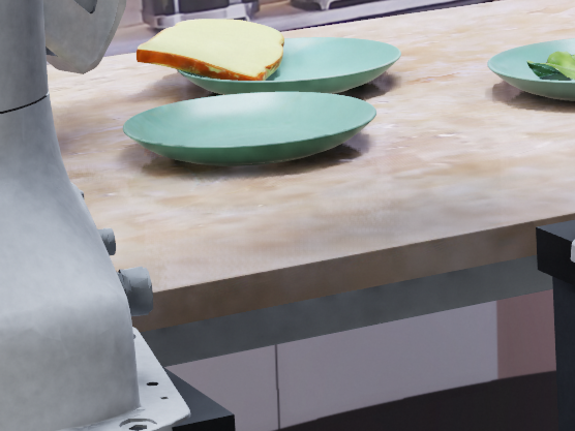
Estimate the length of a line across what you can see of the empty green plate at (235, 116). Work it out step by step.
True size ≈ 17.2 cm
Opposite edges: (128, 136), (371, 121)
Size in pixels = √((371 − 128)² + (136 − 121)²) = 243 px
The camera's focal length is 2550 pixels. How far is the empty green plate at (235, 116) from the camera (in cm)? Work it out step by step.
Distance from the camera = focal length × true size / size in pixels = 2550 × 17.2 / 243 = 180.5 cm
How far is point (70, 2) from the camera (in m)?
1.870
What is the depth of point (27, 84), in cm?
119.0
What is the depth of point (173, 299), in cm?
145.2
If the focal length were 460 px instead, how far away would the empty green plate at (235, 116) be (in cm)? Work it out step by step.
Distance from the camera = focal length × true size / size in pixels = 460 × 17.2 / 243 = 32.6 cm
